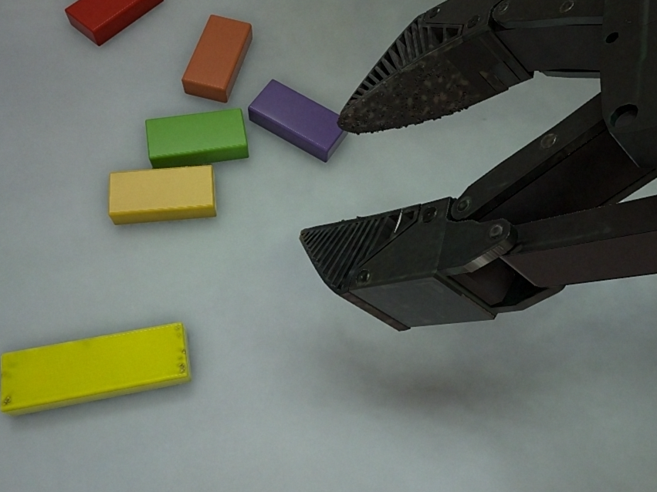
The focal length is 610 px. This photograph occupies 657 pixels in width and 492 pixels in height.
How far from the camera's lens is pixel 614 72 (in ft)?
0.39

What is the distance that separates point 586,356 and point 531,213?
234 mm

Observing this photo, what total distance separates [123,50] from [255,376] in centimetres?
24.7

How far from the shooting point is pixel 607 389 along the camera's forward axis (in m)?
0.34

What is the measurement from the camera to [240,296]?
0.36 m

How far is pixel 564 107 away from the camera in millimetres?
426

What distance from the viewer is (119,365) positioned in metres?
0.32

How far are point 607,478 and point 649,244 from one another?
0.25 metres

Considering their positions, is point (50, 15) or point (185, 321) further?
point (50, 15)

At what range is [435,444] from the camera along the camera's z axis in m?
0.33

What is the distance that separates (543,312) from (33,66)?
0.37 m

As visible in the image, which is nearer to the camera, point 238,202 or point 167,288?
point 167,288

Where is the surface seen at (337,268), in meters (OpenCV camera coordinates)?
(0.003, 0.007, 0.185)

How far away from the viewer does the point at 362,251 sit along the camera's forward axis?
0.18 metres

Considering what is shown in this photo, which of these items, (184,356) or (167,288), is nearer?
(184,356)

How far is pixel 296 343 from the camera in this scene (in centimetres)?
34.6

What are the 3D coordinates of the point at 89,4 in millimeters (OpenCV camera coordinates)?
(-163, -166, 420)
